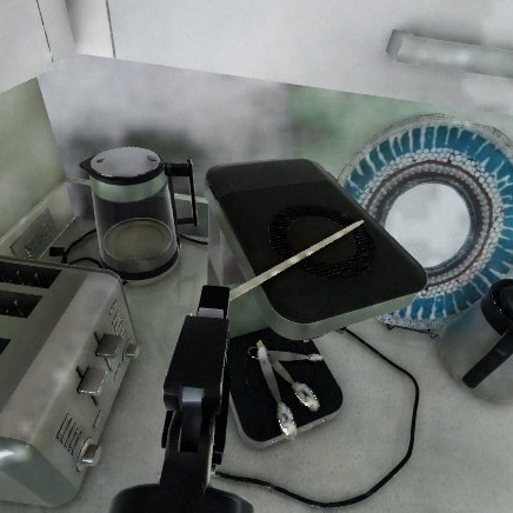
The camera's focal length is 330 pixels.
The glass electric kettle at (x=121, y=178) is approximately 0.199 m in width.
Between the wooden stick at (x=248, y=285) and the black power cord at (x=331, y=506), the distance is 0.382 m.
